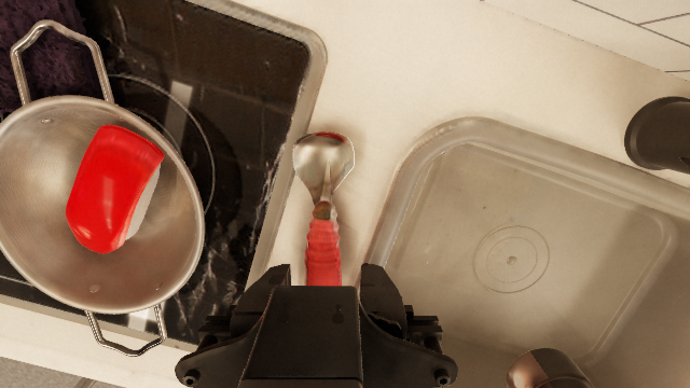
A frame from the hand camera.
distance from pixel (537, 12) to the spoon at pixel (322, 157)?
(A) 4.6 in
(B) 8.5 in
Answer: (A)
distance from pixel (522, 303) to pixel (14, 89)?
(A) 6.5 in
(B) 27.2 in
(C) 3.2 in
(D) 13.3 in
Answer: (D)
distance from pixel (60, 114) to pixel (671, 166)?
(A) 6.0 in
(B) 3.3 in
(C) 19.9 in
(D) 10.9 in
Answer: (D)
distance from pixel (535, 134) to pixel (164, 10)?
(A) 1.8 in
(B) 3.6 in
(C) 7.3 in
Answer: (C)
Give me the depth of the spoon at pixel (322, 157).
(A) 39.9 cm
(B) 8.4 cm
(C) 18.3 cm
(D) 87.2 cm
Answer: (C)
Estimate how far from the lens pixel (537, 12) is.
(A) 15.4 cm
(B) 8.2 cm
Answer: (A)
